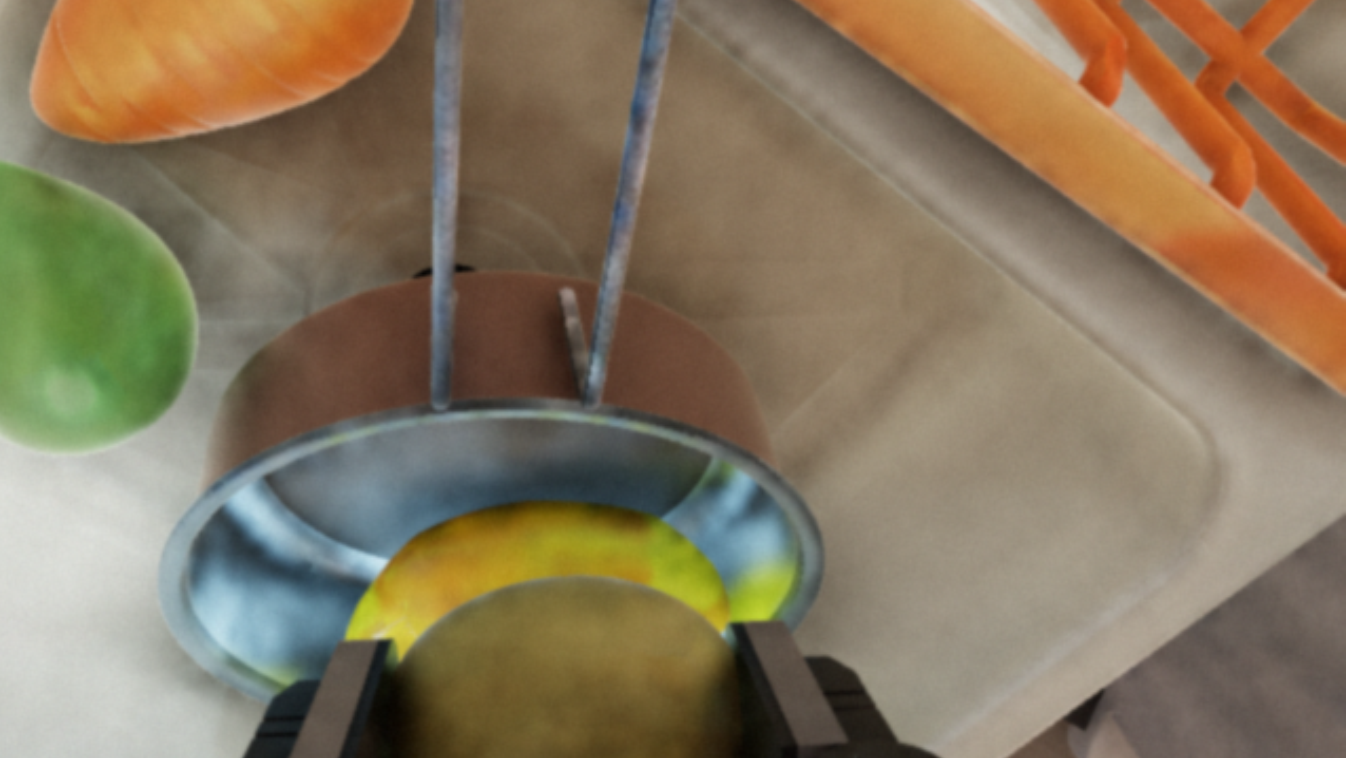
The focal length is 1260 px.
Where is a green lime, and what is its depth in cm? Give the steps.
Pixel: (102, 302)
Edges: (14, 445), (98, 194)
Apparent size = sqrt((98 - 14)**2 + (445 - 194)**2) = 265 px
Actual size ~ 3.6 cm
Depth = focal length * actual size / apparent size = 1260 * 3.6 / 265 = 17.1 cm
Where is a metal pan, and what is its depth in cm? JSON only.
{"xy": [298, 450], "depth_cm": 15.4}
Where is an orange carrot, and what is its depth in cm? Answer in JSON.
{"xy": [155, 5], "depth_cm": 14.4}
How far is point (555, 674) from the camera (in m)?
0.140
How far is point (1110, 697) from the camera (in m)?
0.317
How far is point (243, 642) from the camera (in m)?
0.207
